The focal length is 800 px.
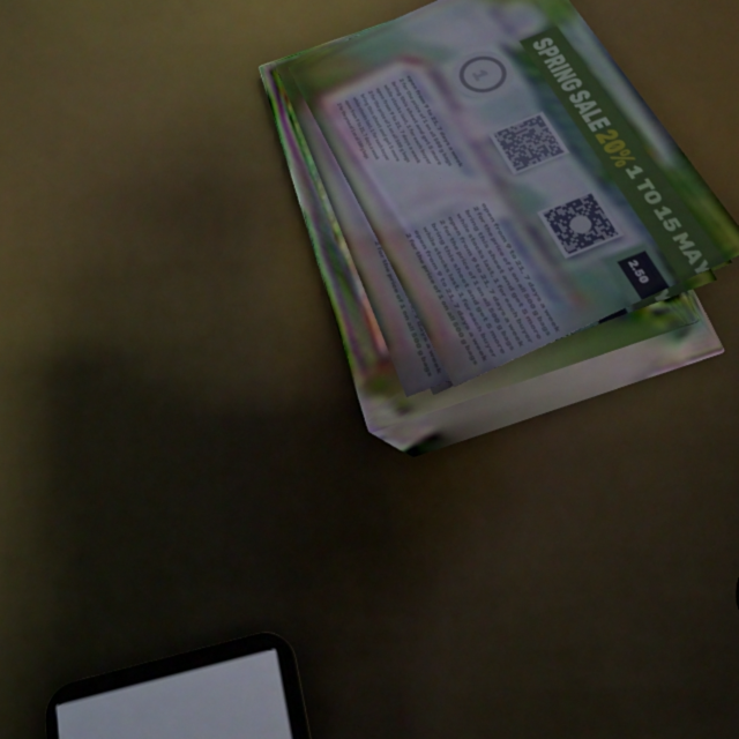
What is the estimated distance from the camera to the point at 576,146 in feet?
0.87

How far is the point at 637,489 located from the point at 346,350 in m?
0.10

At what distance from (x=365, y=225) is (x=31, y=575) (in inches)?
6.23

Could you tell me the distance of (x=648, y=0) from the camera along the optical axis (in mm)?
310

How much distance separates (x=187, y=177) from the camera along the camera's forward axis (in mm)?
309

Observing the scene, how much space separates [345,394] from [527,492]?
67 millimetres

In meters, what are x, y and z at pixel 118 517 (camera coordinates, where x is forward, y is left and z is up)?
(0.264, 0.083, -0.049)

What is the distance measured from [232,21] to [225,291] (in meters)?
0.13

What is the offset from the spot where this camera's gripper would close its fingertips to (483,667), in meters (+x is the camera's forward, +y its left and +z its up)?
(0.153, -0.040, -0.068)

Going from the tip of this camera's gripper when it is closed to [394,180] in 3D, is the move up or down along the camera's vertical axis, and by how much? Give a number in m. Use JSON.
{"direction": "up", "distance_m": 0.082}

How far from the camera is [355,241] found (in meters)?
0.27

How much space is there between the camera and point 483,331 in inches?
9.63

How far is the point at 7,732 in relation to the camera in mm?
244

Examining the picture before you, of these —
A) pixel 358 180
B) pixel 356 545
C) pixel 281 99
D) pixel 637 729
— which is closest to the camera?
pixel 637 729

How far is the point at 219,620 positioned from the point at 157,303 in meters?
0.12

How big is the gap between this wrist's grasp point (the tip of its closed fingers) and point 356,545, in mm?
175

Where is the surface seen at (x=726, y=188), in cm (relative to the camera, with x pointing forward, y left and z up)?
(27.7, -12.4, 6.2)

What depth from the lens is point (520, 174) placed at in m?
0.26

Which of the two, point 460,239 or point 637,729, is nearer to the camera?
point 637,729

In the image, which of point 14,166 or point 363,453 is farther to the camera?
point 14,166

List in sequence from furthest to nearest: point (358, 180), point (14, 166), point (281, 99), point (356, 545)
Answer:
point (14, 166) > point (281, 99) > point (358, 180) > point (356, 545)

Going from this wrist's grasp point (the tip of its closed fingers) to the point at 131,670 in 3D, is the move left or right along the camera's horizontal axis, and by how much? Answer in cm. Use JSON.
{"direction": "left", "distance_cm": 6.3}

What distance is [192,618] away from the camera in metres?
0.25

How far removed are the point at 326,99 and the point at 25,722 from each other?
0.742 feet

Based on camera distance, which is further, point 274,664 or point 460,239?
point 460,239

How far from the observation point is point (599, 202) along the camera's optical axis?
25.5 cm

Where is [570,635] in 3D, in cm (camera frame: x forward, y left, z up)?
(23.3, -5.9, -7.7)
